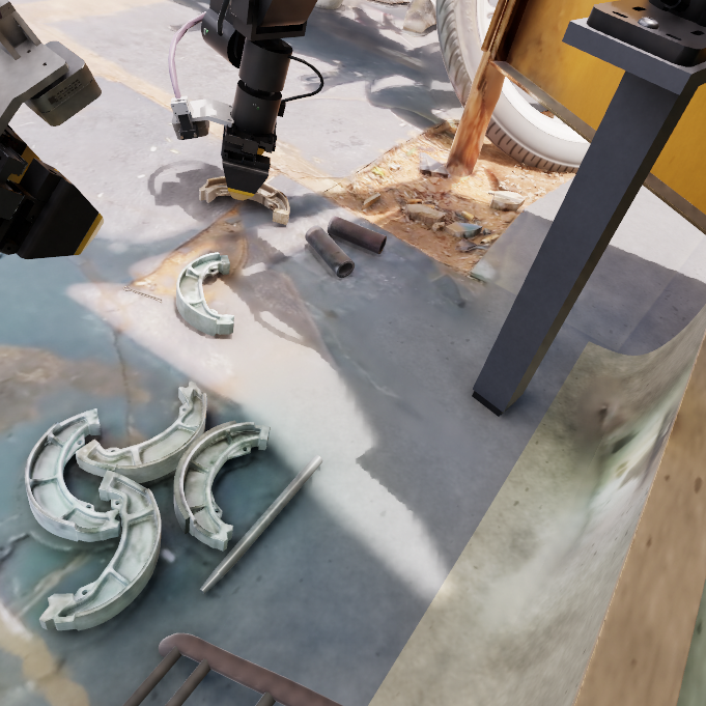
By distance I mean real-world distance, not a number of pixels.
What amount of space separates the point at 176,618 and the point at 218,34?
0.65 meters

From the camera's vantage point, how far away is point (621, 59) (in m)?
0.36

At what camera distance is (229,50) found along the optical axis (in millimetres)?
758

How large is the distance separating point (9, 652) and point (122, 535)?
0.10 m

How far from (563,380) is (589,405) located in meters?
0.04

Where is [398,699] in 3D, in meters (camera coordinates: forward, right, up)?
(0.451, 0.033, -0.253)

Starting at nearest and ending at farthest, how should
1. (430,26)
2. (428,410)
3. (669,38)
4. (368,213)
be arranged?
(669,38), (428,410), (368,213), (430,26)

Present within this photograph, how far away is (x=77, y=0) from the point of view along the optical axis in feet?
4.20

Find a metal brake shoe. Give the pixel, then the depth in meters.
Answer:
(67, 509), 0.493 meters

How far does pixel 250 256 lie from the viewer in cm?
78.9

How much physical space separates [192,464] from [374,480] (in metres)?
0.17

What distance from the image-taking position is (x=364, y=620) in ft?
1.60

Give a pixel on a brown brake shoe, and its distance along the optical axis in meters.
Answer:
(270, 199), 0.852 meters

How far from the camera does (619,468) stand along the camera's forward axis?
1.869 feet

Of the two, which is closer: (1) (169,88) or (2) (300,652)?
(2) (300,652)

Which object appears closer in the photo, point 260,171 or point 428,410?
point 428,410

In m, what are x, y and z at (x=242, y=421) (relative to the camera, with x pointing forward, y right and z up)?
(0.604, -0.108, -0.067)

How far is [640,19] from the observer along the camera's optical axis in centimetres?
35.8

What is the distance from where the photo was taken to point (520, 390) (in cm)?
66.2
